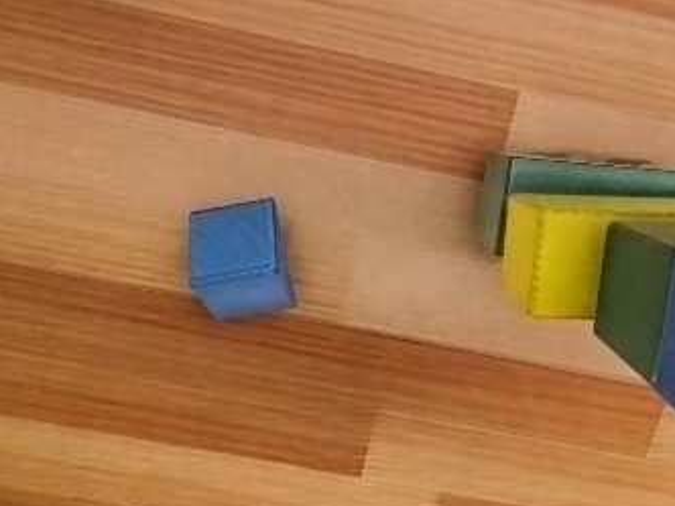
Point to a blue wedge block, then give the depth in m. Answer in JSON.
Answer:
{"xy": [232, 277], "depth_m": 0.178}

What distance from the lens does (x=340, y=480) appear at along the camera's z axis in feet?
0.708

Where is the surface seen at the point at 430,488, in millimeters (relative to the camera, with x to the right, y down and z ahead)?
(36, 91, 216)

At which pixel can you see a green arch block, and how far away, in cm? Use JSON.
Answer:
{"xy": [554, 175], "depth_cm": 15.9}

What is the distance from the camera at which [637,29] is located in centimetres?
17.5

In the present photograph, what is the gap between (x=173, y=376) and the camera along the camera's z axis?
20.7 cm

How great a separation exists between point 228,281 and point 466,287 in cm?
8.1

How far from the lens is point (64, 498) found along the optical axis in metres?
0.221

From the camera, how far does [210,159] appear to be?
18.9cm

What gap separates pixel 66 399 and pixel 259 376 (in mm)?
72

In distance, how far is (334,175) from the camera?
7.43 inches

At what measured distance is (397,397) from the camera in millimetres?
207

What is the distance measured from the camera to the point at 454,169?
7.37 inches

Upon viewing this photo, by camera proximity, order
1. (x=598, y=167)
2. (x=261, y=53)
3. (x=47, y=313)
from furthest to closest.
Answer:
(x=47, y=313) → (x=261, y=53) → (x=598, y=167)

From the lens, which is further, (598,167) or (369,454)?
(369,454)

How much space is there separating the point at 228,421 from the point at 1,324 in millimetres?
88

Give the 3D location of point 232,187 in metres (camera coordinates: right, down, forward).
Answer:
(-0.035, -0.022, 0.191)

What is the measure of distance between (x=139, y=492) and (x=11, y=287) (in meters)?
0.091

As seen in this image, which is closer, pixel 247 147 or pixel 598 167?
pixel 598 167
